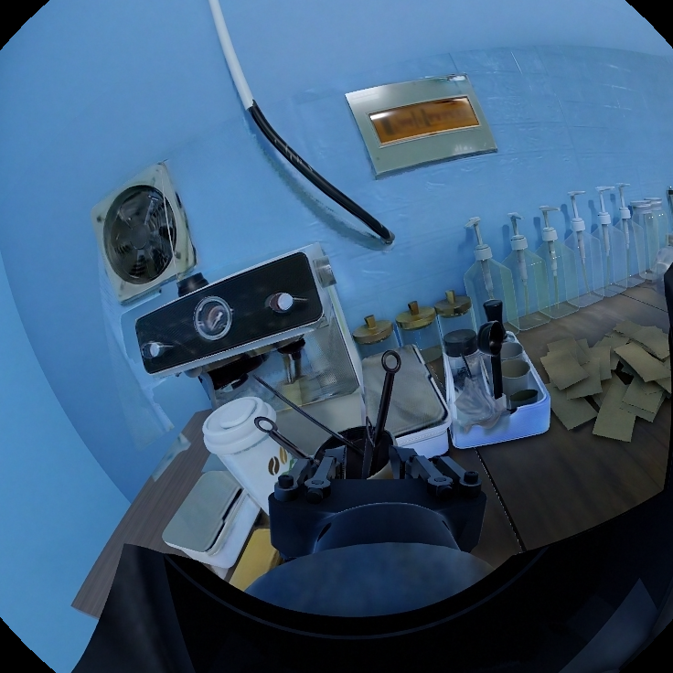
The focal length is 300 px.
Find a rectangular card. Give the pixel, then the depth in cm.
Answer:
[618, 420], 28.3 cm

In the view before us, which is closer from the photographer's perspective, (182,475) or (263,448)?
(263,448)

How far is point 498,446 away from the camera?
0.36 metres

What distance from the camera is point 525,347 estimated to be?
0.56 meters

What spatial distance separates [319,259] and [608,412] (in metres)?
0.47

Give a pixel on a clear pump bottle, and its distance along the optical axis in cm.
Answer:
(538, 304), 58.7 cm

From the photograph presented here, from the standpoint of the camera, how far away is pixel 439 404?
1.313ft

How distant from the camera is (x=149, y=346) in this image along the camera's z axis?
375 millimetres

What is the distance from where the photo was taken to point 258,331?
1.226ft

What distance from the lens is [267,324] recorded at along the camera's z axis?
14.63 inches

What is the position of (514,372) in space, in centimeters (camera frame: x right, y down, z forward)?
(28.1, 5.8, 42.2)

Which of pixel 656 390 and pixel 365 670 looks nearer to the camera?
pixel 365 670

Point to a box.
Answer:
(239, 527)

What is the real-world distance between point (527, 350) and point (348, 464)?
45.0cm

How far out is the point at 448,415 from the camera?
0.37m

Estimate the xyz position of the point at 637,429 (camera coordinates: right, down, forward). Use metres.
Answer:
(0.410, 0.128, 0.253)

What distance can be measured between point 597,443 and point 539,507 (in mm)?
131

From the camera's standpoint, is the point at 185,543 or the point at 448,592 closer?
the point at 448,592

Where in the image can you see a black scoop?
[492,336]

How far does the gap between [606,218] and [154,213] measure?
115.0 cm

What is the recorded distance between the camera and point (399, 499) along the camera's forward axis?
11.1cm
